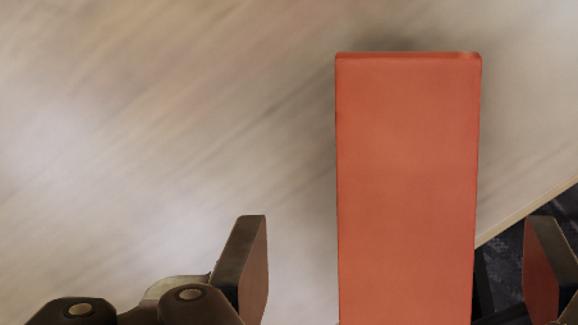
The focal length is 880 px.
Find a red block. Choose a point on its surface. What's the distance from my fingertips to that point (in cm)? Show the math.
Where the fingertips would meet: pixel (397, 245), depth: about 21.0 cm
Red block: pixel (384, 161), depth: about 22.3 cm
Ahead = object depth - fingertip depth = 22.3 - 21.0 = 1.3 cm
Right of the fingertips: about -0.3 cm
Down from the fingertips: about -2.0 cm
Straight-line distance = sqrt(ahead^2 + right^2 + down^2) = sqrt(1.3^2 + (-0.3)^2 + (-2.0)^2) = 2.4 cm
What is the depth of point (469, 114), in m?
0.22
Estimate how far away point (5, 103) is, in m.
0.26
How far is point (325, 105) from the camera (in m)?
0.26
